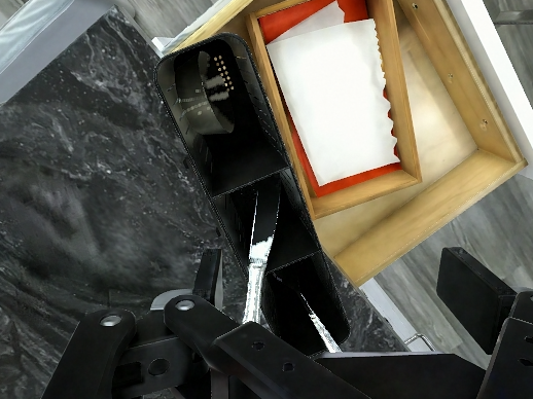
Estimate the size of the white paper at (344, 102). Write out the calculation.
Real size ≈ 21.7 cm
Opposite edges: (313, 14), (368, 170)
Apparent size = √((368 − 313)² + (170 − 14)²) = 165 px
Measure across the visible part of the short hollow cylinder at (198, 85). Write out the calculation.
Real size ≈ 5.6 cm
Opposite edges: (188, 59), (218, 133)
Apparent size = √((218 − 188)² + (133 − 59)²) = 80 px
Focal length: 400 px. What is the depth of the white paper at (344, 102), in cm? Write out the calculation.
Distance = focal length × real size ÷ apparent size = 400 × 21.7 ÷ 165 = 52.6 cm
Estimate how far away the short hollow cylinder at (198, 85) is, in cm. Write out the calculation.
Distance = focal length × real size ÷ apparent size = 400 × 5.6 ÷ 80 = 28.0 cm
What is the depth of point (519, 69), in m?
1.299
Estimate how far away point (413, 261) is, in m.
1.515
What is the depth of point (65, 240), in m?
0.384
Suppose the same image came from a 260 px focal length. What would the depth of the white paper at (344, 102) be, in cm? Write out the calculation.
Distance = focal length × real size ÷ apparent size = 260 × 21.7 ÷ 165 = 34.2 cm
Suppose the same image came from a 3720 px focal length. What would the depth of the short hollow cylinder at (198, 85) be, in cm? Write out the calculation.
Distance = focal length × real size ÷ apparent size = 3720 × 5.6 ÷ 80 = 260.4 cm
